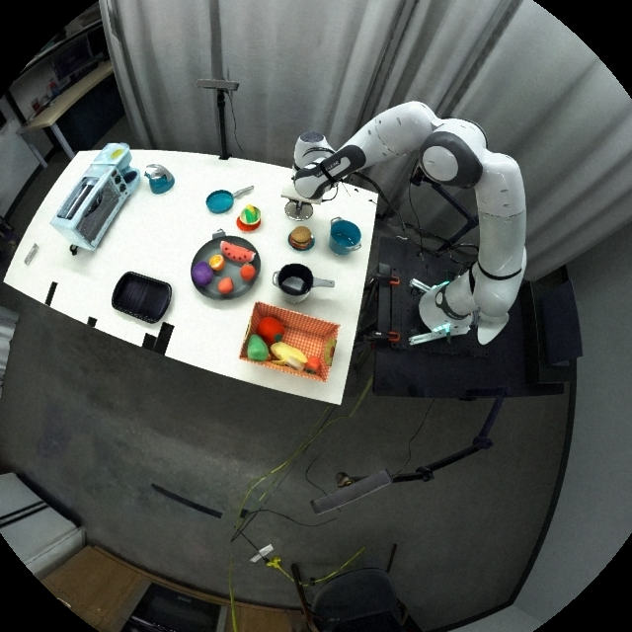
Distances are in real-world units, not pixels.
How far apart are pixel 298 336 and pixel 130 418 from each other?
1.352 meters

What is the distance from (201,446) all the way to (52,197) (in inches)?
68.56

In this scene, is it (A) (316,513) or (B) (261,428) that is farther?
(B) (261,428)

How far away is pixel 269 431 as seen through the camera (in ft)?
4.768

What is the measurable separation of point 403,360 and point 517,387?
2.053ft

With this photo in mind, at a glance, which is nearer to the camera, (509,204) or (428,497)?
(509,204)

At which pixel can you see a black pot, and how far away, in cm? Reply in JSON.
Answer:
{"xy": [290, 279], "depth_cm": 91.0}

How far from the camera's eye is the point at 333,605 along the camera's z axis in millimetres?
795

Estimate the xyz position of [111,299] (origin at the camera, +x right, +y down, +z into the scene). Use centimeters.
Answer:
(-77.2, -6.1, 78.6)

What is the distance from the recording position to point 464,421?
1655 mm

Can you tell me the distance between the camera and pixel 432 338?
0.853 metres

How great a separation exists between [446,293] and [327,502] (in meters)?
0.634

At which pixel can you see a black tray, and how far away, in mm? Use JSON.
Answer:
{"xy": [152, 302], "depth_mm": 810}

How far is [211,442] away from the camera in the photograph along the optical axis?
1.374 meters

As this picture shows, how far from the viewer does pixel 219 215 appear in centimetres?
94.1

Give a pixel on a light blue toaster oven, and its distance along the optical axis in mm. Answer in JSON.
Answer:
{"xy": [118, 184], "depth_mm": 787}

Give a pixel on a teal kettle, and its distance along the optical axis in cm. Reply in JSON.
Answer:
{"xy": [169, 182], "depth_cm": 91.4}

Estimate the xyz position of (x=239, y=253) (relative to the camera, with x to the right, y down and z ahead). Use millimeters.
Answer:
(-259, -212, 853)

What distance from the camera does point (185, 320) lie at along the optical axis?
0.817 meters

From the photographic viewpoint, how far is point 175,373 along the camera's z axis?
4.750 ft

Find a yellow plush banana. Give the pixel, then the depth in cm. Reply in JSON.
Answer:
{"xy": [298, 357], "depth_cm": 76.5}

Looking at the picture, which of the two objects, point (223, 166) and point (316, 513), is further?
point (223, 166)

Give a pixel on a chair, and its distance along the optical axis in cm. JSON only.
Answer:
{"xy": [351, 601], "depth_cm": 81.4}
